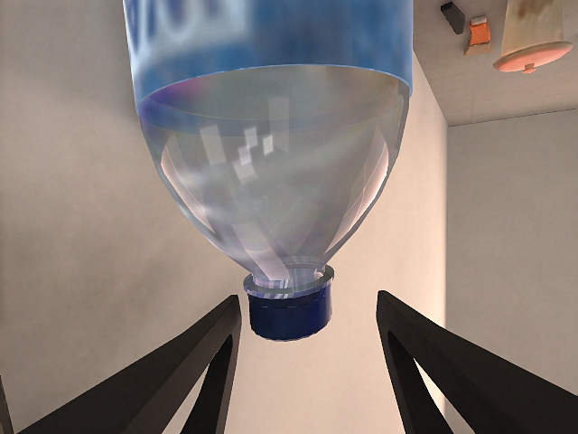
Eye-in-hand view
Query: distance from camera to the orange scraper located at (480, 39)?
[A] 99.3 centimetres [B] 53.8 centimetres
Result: B
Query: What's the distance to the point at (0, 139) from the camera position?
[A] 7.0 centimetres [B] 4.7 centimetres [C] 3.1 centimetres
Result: A
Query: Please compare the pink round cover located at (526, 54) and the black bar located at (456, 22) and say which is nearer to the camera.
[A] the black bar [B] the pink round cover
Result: B
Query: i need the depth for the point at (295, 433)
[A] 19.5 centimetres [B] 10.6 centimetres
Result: A
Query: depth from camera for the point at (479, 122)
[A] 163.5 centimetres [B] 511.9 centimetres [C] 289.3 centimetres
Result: A
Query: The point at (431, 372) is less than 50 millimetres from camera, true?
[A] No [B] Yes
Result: A
